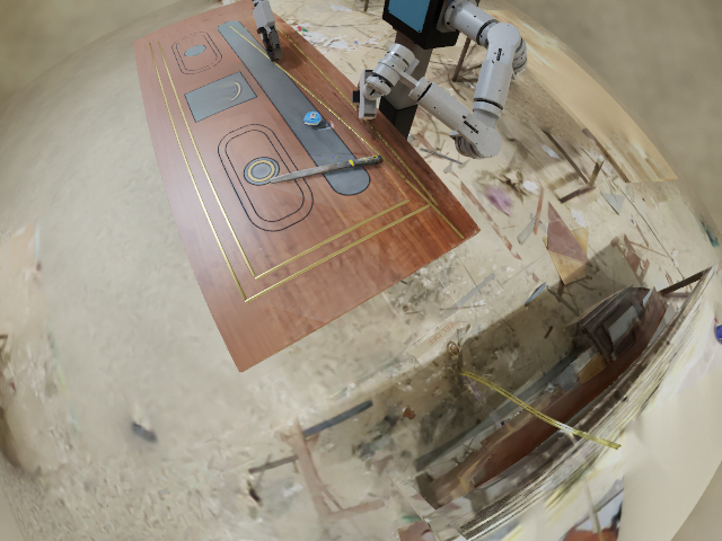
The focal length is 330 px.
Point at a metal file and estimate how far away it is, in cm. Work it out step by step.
Pixel: (369, 162)
Edge pixels: (269, 179), (382, 158)
Apparent size = sqrt((382 - 269)^2 + (179 - 158)^2) = 115 px
Actual size: about 38.4 cm
Distance from the camera = focal length * actual size / apparent size = 330 * 38.4 / 115 = 110.2 cm
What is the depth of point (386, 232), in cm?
98.7
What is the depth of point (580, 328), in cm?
176.6
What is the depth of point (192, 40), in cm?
132.9
